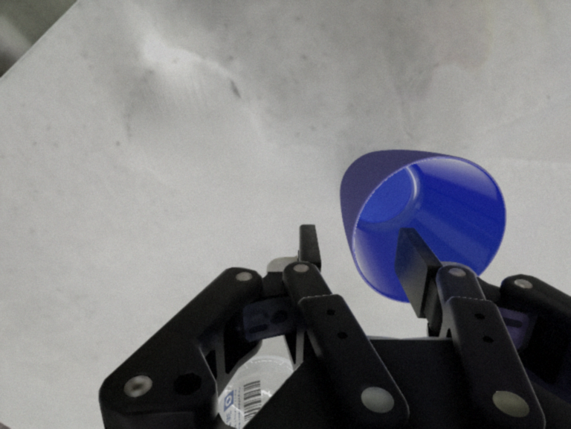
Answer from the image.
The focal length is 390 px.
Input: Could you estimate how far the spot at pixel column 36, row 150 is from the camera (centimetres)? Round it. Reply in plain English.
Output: The scene depth at the spot at pixel column 36, row 150 is 23 centimetres.
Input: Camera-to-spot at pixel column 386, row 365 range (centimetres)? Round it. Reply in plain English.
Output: The spot at pixel column 386, row 365 lies at roughly 9 centimetres from the camera.
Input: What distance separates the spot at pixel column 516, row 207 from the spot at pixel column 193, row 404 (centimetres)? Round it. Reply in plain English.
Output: A string stretched from the spot at pixel column 516, row 207 to the spot at pixel column 193, row 404 would measure 28 centimetres.
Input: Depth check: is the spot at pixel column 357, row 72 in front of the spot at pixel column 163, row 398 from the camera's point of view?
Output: No
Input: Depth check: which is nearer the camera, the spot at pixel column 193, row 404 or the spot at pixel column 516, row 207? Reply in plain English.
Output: Of the spot at pixel column 193, row 404 and the spot at pixel column 516, row 207, nearest the camera position is the spot at pixel column 193, row 404.
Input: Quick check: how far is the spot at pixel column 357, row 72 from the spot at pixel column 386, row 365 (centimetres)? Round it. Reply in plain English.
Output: The vector from the spot at pixel column 357, row 72 to the spot at pixel column 386, row 365 has a length of 19 centimetres.
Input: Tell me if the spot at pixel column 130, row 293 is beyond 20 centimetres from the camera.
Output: Yes
